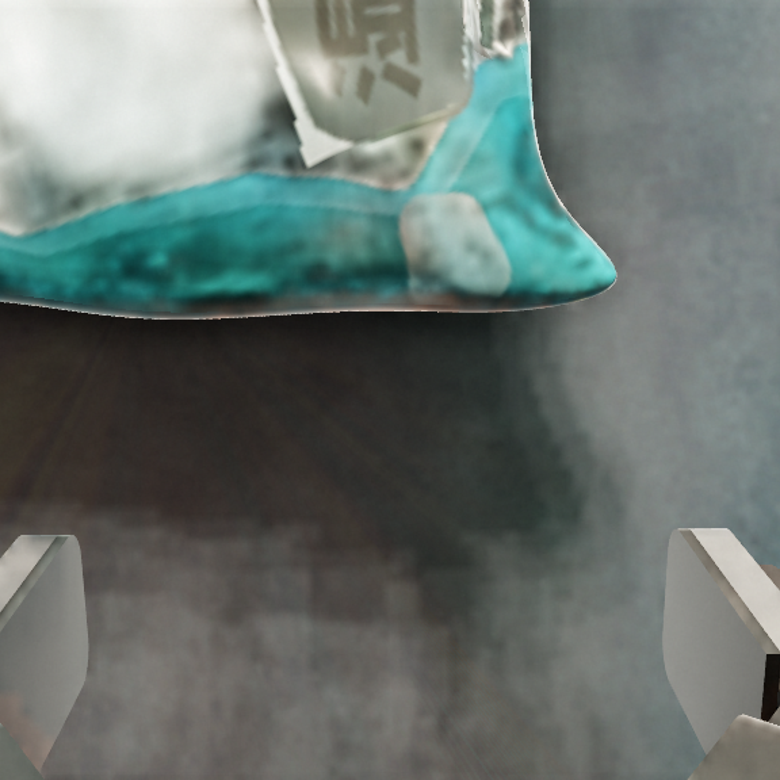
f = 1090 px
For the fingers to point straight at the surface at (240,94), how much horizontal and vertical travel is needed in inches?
1.0 left, 2.6 up
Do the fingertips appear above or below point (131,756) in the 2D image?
above
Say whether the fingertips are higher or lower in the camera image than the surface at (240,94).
lower
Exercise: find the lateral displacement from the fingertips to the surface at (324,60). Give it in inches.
0.4 left
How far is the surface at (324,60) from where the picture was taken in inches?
8.2
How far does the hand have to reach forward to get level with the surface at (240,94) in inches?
3.0
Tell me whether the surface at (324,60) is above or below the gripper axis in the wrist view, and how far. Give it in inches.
2.9 up
